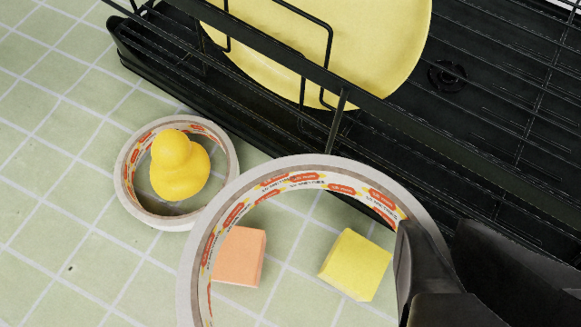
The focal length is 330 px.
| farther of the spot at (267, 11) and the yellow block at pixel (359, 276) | The spot at (267, 11) |
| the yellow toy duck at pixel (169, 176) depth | 243 millimetres |
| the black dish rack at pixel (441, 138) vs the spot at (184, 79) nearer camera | The black dish rack at pixel (441, 138) |
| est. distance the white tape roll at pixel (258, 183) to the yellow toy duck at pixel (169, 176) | 142 millimetres |
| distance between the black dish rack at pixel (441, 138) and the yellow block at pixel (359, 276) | 107 millimetres |
